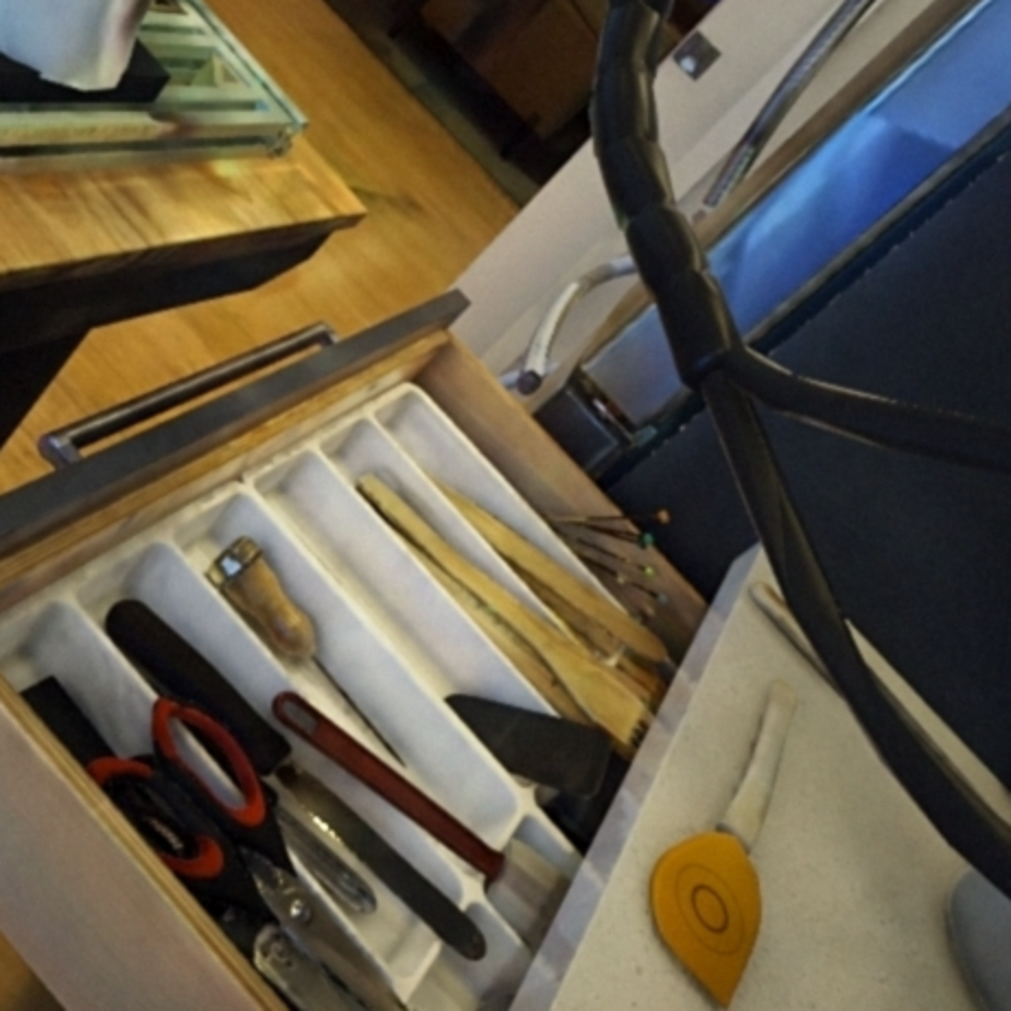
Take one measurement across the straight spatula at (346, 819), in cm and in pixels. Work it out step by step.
Real size: about 27.7 cm
Edge pixels: (111, 606), (485, 945)
Apparent size = sqrt((485 - 111)^2 + (945 - 606)^2) = 505 px
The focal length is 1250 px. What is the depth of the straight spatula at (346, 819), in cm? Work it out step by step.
Depth = focal length * real size / apparent size = 1250 * 27.7 / 505 = 68.6 cm
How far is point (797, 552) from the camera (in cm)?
13.3
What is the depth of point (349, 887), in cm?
70.0
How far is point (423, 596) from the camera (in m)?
0.89
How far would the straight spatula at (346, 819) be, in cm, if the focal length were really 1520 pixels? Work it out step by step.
Depth = focal length * real size / apparent size = 1520 * 27.7 / 505 = 83.4 cm
